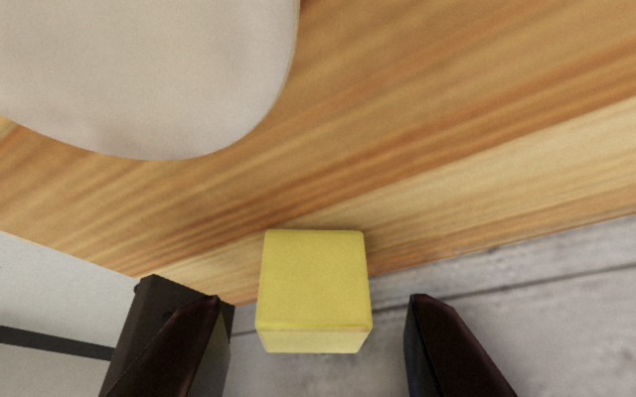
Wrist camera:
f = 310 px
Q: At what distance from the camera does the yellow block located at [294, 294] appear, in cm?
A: Approximately 8.2 centimetres.
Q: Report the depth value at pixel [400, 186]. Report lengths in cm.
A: 8.0 centimetres.
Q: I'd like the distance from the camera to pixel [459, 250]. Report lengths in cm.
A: That's 10.8 centimetres.
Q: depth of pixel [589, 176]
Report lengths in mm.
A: 77 millimetres, roughly.
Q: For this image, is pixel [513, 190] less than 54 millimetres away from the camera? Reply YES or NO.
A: NO
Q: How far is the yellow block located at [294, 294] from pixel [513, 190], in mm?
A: ~64 millimetres
